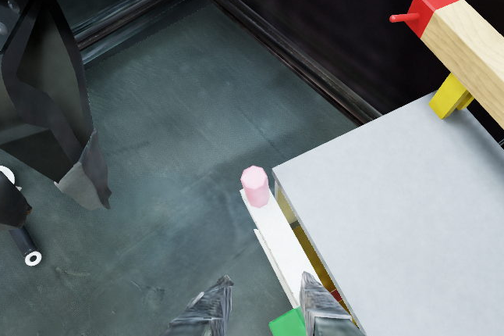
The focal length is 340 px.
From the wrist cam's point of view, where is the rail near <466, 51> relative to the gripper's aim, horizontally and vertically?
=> 9.7 cm right and 7.1 cm up, then it's aligned.
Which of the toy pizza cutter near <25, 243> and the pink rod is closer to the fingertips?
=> Looks like the pink rod.
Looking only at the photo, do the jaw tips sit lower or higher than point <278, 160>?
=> In the photo, the jaw tips appear lower than point <278, 160>.
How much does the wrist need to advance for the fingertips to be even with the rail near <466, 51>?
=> About 7.9 cm, forward only.
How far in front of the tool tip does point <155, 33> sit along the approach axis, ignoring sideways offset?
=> Looks like 36.3 cm.
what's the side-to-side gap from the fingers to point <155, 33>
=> Approximately 15.2 cm left.
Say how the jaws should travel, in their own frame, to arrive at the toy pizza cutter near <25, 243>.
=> In the end effector's own frame, reaching the toy pizza cutter near <25, 243> takes a move of 22.7 cm left, 11.1 cm down and 13.9 cm forward.
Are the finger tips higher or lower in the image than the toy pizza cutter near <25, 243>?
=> In the image, the finger tips appear lower than the toy pizza cutter near <25, 243>.
